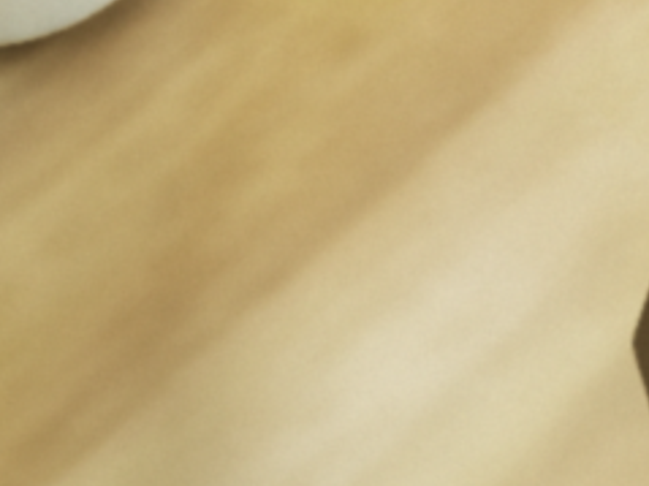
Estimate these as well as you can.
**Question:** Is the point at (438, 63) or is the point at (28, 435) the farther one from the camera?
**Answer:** point at (438, 63)

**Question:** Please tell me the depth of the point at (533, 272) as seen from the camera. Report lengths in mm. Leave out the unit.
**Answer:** 224

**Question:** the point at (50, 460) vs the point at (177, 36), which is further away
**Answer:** point at (177, 36)

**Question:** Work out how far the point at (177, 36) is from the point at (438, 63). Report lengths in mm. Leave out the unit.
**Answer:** 41

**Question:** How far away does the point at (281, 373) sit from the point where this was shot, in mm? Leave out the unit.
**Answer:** 213

